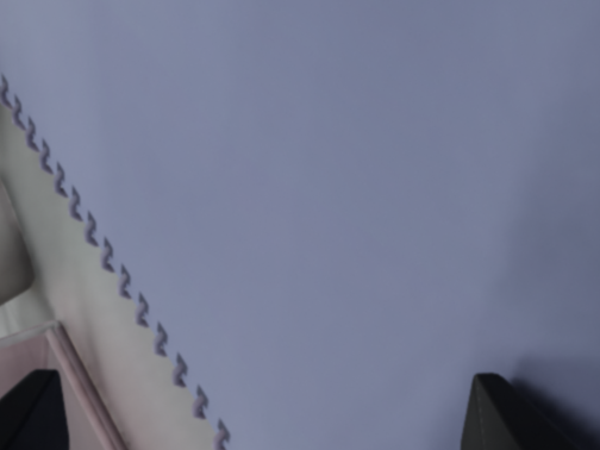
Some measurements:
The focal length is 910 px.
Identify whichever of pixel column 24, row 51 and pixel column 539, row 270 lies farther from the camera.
pixel column 24, row 51
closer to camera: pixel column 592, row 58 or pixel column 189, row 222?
pixel column 592, row 58
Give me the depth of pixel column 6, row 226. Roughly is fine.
33 centimeters
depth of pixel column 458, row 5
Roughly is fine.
10 centimeters
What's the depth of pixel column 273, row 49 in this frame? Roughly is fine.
13 centimeters
